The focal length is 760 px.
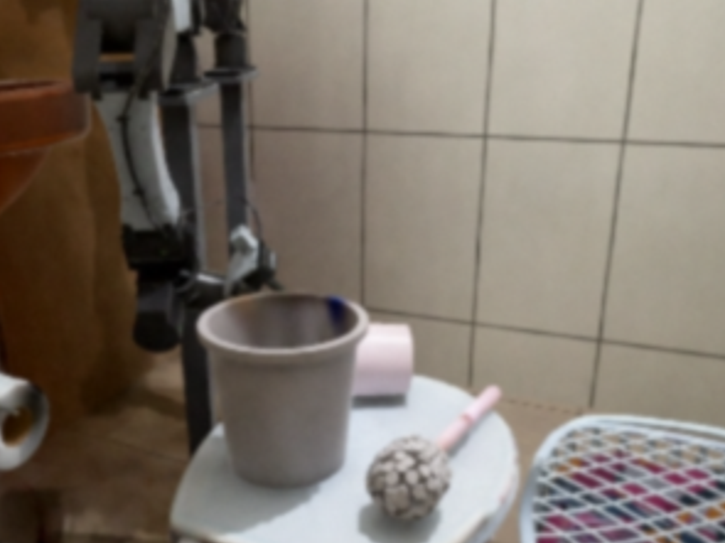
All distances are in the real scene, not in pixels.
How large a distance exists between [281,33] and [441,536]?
1.44 m

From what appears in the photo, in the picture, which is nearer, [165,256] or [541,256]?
[165,256]

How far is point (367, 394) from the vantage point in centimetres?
100.9

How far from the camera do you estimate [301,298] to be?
90.6 cm

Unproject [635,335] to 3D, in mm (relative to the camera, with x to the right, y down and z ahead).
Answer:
(626, 148, 1799)

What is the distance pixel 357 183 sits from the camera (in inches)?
76.06

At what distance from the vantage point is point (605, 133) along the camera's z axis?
1.70m

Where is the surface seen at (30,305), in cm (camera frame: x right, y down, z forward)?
(-71.8, 7.5, 160.9)

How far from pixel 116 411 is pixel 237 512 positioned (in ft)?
3.84

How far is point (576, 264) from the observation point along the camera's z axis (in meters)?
1.80

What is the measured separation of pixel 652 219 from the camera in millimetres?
1713

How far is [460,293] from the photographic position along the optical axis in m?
1.92

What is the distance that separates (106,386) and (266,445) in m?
1.22

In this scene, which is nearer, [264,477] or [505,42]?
[264,477]

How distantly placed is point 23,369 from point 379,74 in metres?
1.05

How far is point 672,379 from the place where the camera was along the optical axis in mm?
1798

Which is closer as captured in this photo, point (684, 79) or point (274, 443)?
point (274, 443)
